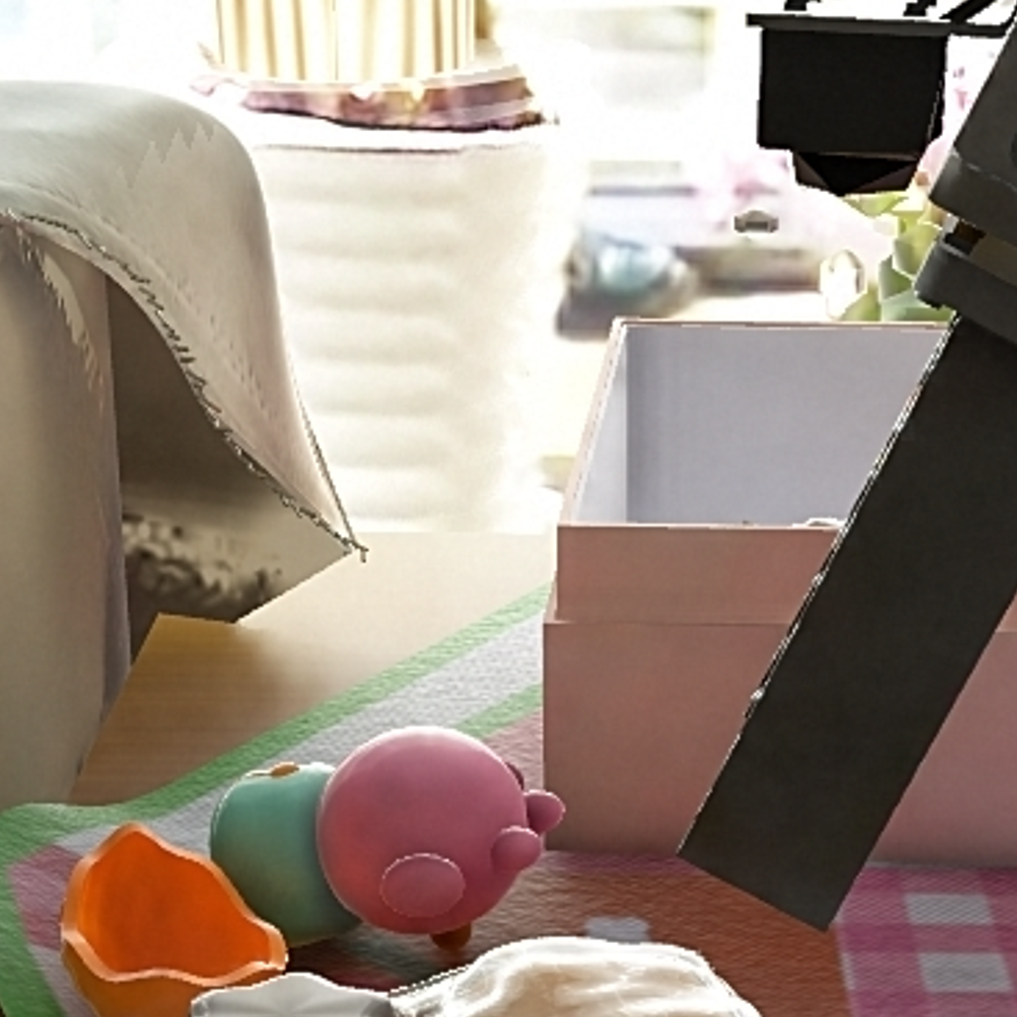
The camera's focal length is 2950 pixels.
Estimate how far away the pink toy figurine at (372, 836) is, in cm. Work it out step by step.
Real span ≈ 6.2 cm
Opposite edges: (210, 834), (539, 840)
Span in the image = √((539 - 210)² + (840 - 834)²) = 329 px
Depth = focal length · real span / span in the image = 2950 · 6.2 / 329 = 55.6 cm
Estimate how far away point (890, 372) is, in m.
0.739
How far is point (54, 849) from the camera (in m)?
0.567
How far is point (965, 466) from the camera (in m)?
0.381
